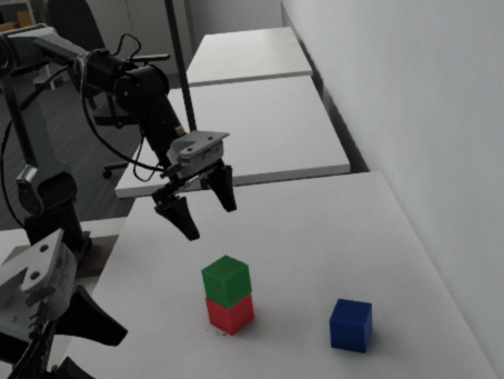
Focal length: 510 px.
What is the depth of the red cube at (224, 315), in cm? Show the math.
Real size ≈ 7.0 cm
Edges: (208, 317), (253, 313)
Size in the image = √((253 − 208)² + (317 − 313)²) = 45 px
Distance from the camera = focal length × real size ÷ size in the image = 510 × 7.0 ÷ 45 = 79.3 cm
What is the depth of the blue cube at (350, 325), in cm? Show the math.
Real size ≈ 6.8 cm
Edges: (347, 349), (354, 301)
Size in the image = √((354 − 347)² + (349 − 301)²) = 49 px
Distance from the camera = focal length × real size ÷ size in the image = 510 × 6.8 ÷ 49 = 70.8 cm
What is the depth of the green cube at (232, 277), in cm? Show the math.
Real size ≈ 7.8 cm
Edges: (206, 294), (248, 268)
Size in the image = √((248 − 206)² + (294 − 268)²) = 49 px
Distance from the camera = focal length × real size ÷ size in the image = 510 × 7.8 ÷ 49 = 81.2 cm
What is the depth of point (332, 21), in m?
1.83
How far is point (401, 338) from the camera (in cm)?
74.2
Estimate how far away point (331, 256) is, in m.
0.95
